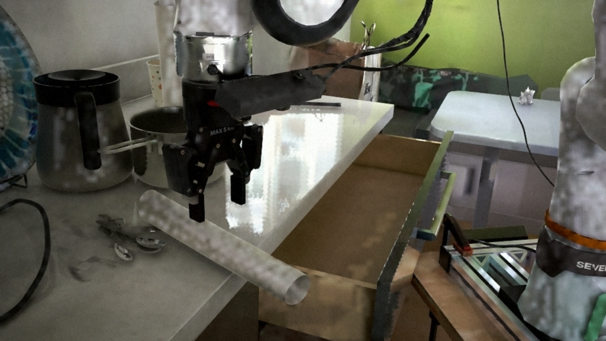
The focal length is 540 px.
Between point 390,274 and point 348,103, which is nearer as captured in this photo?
point 390,274

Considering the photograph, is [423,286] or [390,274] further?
[423,286]

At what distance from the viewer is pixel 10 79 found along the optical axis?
0.960m

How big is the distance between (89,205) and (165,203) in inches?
6.85

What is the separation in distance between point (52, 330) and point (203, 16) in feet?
1.191

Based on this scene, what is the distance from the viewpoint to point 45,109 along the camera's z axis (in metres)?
0.848

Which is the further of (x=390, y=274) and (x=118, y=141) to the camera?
(x=118, y=141)

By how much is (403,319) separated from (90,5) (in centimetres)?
155.2

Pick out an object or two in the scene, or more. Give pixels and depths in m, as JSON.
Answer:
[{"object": "black power cord", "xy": [10, 311], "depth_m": 0.576}, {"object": "whitish cylinder", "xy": [206, 234], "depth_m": 0.687}, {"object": "steel measuring spoons", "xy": [126, 232], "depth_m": 0.741}]

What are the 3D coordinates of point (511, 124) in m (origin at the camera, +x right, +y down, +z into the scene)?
(0.788, -0.176, 2.048)

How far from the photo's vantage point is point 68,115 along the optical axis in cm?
84.1

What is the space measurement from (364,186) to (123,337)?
3.026 feet

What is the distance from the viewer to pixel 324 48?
6.997 ft

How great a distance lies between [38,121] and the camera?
2.863 feet

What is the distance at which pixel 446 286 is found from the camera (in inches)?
38.95

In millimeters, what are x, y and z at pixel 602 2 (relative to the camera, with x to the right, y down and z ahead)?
(367, -206, 662)

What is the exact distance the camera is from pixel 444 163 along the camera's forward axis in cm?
130.1

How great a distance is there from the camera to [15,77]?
969 mm
